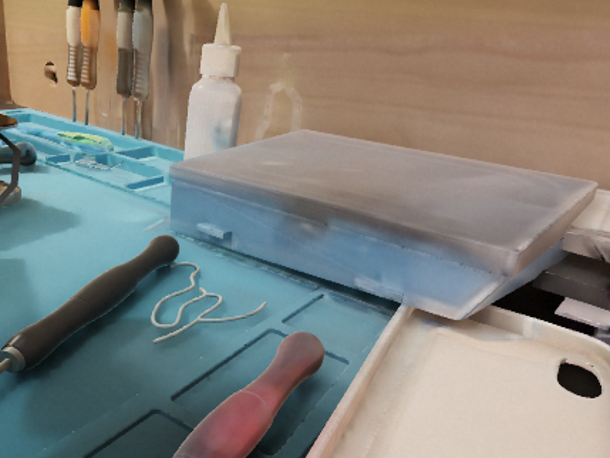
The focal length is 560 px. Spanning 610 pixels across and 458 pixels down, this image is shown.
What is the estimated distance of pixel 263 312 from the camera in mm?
228

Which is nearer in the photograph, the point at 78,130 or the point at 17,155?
the point at 17,155

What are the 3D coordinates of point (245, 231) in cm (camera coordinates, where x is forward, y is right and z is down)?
(26.9, -2.9, 0.1)

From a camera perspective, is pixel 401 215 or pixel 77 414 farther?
pixel 401 215

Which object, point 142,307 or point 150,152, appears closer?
point 142,307

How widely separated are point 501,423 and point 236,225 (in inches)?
5.78

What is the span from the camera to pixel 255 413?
5.71 inches

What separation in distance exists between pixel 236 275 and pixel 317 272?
38mm

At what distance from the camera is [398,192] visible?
26.4 centimetres

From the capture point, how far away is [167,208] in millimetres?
332

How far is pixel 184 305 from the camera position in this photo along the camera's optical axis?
0.220 meters

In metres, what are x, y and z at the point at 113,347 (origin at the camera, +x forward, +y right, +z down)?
(0.191, -0.068, 0.042)

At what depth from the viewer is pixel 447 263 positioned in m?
0.226

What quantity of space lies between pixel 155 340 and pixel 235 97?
0.215 metres

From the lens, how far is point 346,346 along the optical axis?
0.694 feet

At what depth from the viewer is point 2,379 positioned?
0.167 meters

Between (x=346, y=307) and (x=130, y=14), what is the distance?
0.322m

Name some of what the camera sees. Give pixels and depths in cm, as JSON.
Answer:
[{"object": "blue parts box", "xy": [421, 288], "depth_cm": 22.7}, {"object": "black screwdriver", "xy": [105, 292], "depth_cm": 20.3}]
